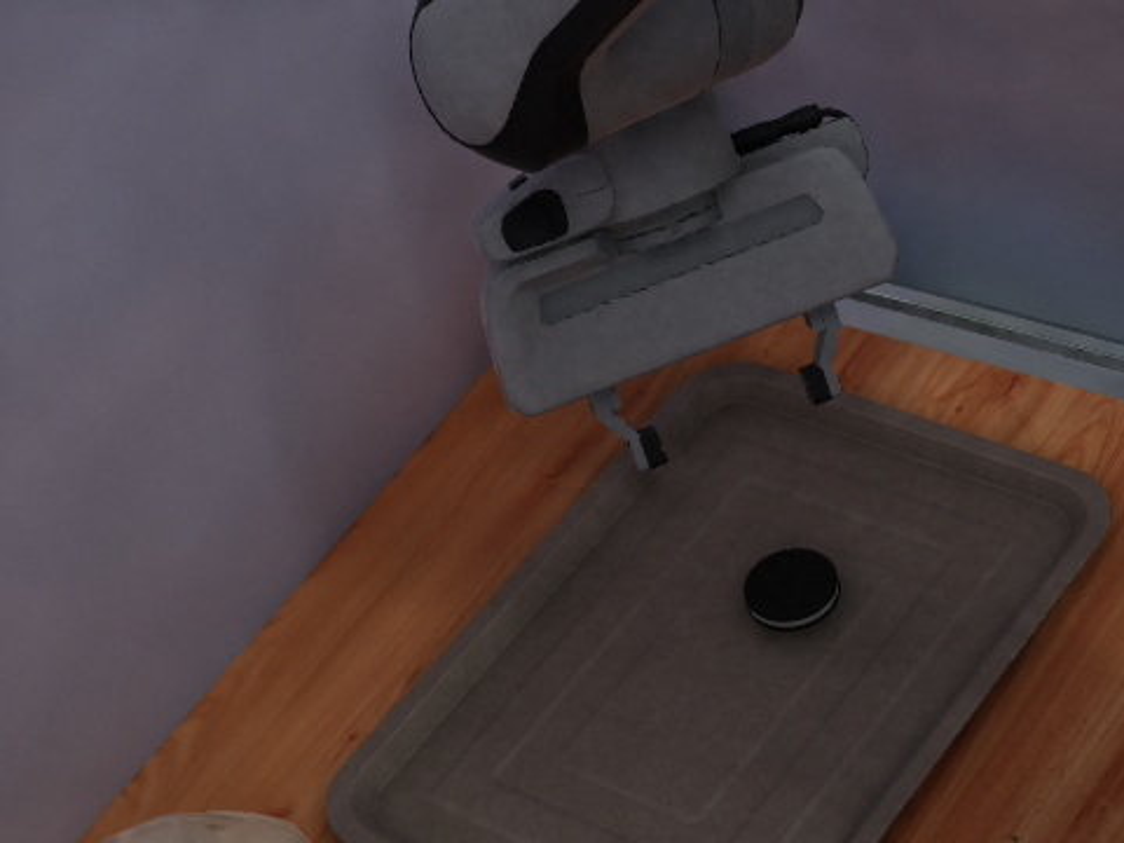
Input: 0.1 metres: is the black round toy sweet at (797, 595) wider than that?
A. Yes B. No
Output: B
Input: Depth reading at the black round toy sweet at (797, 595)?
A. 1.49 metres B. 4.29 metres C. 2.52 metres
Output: A
